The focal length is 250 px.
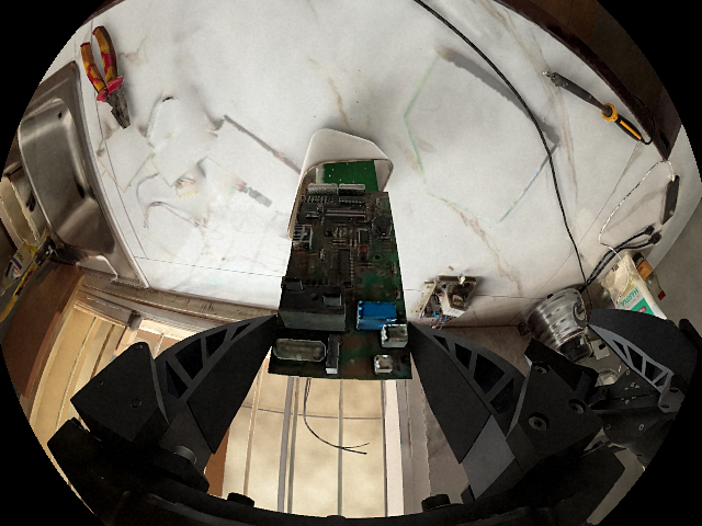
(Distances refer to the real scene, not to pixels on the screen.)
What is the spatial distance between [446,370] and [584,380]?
0.609 ft

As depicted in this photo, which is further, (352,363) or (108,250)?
(108,250)

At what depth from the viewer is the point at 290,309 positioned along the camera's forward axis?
10.2 cm

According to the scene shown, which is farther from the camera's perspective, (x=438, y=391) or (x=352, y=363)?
(x=352, y=363)

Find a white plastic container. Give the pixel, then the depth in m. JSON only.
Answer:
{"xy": [323, 141], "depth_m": 0.218}

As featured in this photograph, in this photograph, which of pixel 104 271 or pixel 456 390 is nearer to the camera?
pixel 456 390

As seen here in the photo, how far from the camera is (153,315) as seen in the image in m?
0.458

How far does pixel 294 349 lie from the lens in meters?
0.101

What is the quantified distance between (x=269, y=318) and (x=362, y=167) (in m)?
0.192

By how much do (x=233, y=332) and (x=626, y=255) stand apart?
2.712 feet

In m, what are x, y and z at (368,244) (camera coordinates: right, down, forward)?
(0.011, -0.011, 0.153)

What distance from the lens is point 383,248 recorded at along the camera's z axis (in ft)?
0.499

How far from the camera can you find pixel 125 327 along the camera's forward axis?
0.412m

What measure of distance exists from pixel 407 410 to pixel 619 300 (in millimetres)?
618

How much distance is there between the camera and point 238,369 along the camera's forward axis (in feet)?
0.250

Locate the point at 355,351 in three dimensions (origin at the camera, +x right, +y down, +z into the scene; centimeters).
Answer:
(0.2, 4.1, 11.0)

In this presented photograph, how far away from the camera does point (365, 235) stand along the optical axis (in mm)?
154

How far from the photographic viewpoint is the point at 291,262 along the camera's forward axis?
142 mm

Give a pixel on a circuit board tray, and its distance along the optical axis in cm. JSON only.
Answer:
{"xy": [441, 290], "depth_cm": 43.6}
